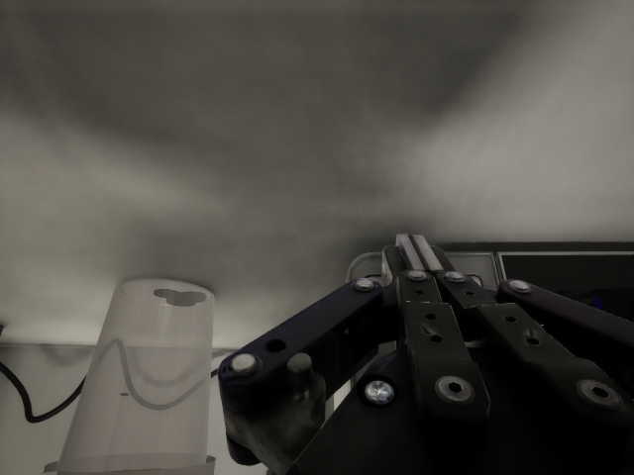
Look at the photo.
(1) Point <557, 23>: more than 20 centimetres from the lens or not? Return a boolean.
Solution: False
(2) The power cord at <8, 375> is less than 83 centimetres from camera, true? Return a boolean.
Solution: True
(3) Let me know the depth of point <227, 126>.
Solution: 12.4 centimetres
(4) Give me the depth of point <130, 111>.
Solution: 11.8 centimetres
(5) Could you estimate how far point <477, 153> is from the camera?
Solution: 13.7 centimetres
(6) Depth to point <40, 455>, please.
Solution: 48.2 centimetres
